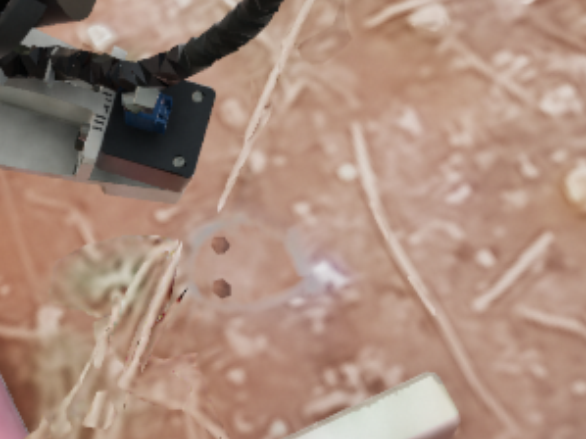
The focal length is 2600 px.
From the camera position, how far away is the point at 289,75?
104.4cm

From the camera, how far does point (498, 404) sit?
0.999 meters

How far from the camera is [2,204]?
1012 millimetres

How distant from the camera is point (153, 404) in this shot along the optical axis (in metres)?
0.978

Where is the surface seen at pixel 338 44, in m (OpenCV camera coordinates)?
(0.018, -0.071, 1.049)

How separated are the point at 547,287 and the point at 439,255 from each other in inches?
1.72

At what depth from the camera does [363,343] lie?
3.303 feet

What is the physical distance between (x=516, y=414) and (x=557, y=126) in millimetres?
125

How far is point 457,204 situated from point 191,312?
11.7cm

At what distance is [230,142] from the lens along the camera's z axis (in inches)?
40.63

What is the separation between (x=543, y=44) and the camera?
1.063 meters

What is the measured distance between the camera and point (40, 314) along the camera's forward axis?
39.23 inches

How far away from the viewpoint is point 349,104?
3.429 ft

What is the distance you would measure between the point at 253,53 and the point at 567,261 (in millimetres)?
150

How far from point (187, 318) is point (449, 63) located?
15.7 cm

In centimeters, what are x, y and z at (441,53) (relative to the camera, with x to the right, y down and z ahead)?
(6.1, -6.7, 105.9)

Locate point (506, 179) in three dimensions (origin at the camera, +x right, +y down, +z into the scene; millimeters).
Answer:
(85, -16, 1039)
